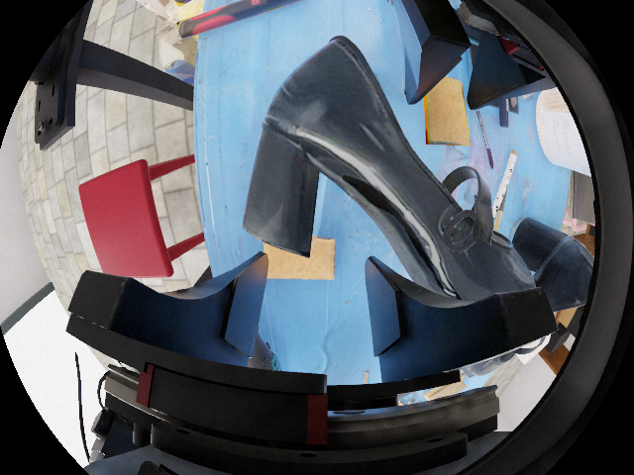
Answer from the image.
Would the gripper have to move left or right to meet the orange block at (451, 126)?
right

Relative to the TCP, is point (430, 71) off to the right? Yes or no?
yes

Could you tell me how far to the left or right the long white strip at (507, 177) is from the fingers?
right: 17.3 cm

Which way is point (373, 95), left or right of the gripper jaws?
right

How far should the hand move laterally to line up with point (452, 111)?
right: 10.0 cm

